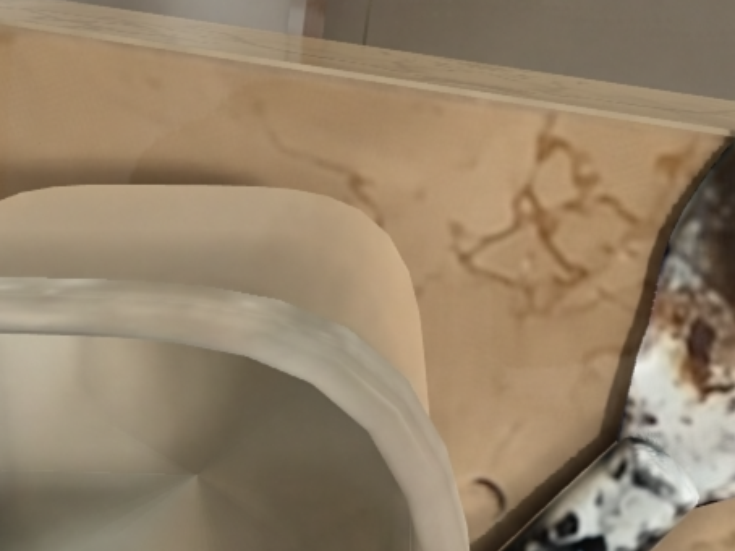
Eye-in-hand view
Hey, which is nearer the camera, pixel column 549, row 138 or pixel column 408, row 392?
Pixel column 408, row 392
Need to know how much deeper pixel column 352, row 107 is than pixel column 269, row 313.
147 mm
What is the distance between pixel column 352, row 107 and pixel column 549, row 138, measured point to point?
54 mm
